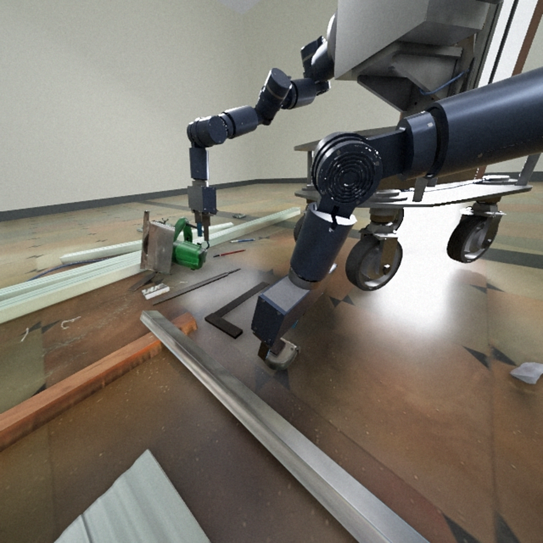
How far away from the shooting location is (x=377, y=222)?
0.504 metres

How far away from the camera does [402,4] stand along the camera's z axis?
16.32 inches

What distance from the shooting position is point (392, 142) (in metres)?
0.217

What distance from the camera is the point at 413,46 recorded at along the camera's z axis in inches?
18.07

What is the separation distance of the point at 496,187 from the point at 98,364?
1037mm

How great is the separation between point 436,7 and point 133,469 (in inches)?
34.97

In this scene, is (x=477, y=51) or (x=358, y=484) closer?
(x=358, y=484)

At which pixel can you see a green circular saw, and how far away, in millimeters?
(160,249), 786 millimeters

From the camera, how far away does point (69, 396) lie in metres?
0.360

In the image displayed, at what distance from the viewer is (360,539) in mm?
203

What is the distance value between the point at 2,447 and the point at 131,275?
1.971ft

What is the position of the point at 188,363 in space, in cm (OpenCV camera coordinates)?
(-15.7, 17.5, 38.8)

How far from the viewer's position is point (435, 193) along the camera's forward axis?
52.7 centimetres

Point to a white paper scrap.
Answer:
(531, 371)

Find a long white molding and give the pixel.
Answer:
(87,282)

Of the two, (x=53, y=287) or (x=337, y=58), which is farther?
(x=53, y=287)

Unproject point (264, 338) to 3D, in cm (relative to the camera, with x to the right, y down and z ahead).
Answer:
(-1.0, 9.6, 29.1)

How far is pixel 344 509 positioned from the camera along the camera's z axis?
8.43 inches

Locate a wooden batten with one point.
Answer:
(66, 392)

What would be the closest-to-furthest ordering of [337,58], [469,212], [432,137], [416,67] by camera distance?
[432,137]
[416,67]
[337,58]
[469,212]

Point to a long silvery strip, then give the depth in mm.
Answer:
(355, 517), 208 mm

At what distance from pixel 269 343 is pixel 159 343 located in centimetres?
30.9
